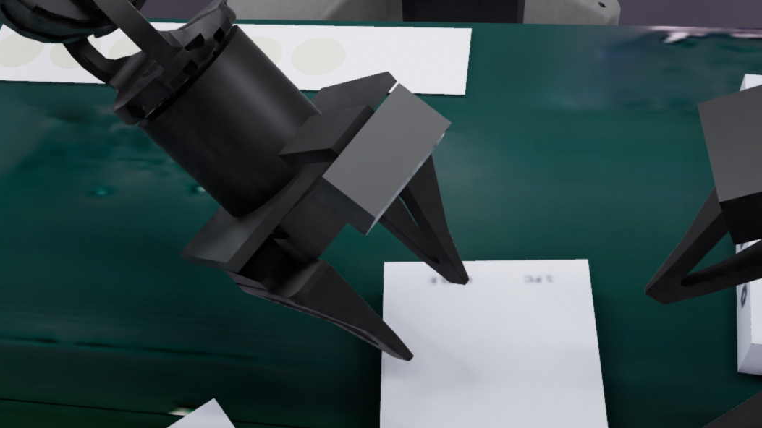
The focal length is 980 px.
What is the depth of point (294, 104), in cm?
38.9
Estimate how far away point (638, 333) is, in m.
0.528
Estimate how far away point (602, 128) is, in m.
0.615
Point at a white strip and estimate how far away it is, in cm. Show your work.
Location: (318, 58)
Edge pixels: (291, 56), (345, 56)
Size in pixels = 345 - 291 = 54 px
Actual size: about 3.8 cm
Depth = focal length * actual size / size in pixels = 980 * 3.8 / 54 = 69.0 cm
